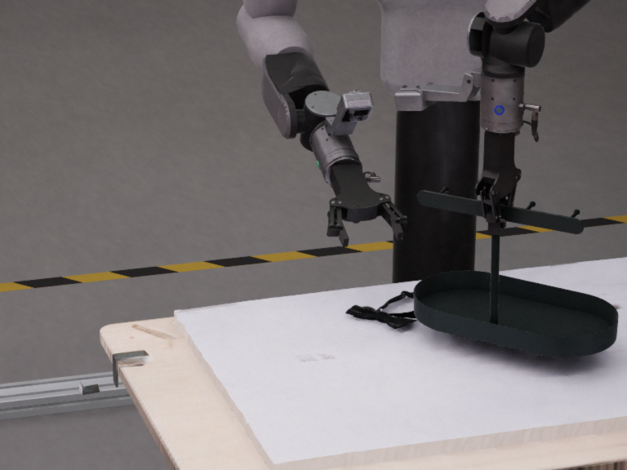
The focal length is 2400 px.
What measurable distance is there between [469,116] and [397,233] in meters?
0.379

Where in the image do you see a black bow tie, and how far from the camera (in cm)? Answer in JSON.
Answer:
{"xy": [389, 319], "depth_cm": 343.5}

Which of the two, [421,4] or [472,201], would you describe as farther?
[421,4]

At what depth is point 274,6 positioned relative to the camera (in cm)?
371.3

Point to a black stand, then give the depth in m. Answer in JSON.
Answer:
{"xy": [453, 308], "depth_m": 3.397}

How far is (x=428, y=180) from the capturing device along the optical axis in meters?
3.679

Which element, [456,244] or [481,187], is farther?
[456,244]

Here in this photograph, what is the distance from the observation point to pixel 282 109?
11.519ft

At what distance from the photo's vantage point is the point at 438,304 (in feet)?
11.180

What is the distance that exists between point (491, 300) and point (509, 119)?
0.268 m

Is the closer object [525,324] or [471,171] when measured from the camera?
[525,324]

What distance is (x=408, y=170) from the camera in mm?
3691

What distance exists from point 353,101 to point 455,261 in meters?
0.483

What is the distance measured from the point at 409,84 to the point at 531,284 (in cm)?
39.1

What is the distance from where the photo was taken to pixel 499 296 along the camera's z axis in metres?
3.434

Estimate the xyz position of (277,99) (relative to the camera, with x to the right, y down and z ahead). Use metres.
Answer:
(-0.054, -0.199, 3.539)

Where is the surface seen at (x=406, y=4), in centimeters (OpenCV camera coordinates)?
(13.8, -34.1, 355.1)

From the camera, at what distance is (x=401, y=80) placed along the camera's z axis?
11.823 ft

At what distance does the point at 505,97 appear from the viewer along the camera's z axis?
3.151 metres
